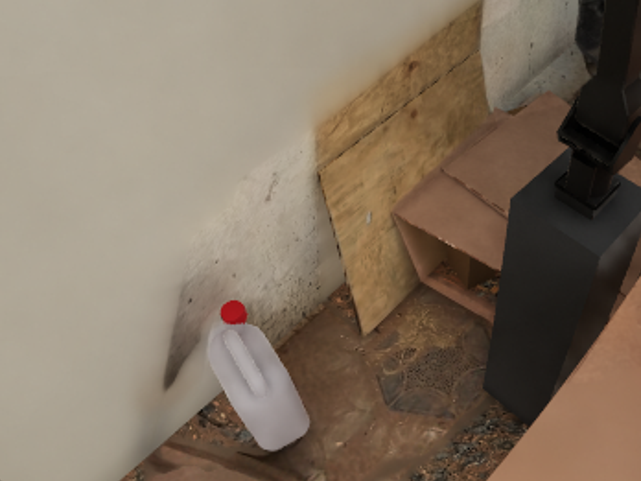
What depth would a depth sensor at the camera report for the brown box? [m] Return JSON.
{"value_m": 1.24}
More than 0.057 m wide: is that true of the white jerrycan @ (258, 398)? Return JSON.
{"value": true}
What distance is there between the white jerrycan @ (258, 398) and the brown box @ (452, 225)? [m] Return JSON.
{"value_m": 0.51}
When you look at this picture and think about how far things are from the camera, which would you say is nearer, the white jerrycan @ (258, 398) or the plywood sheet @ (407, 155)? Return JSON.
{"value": "white jerrycan"}
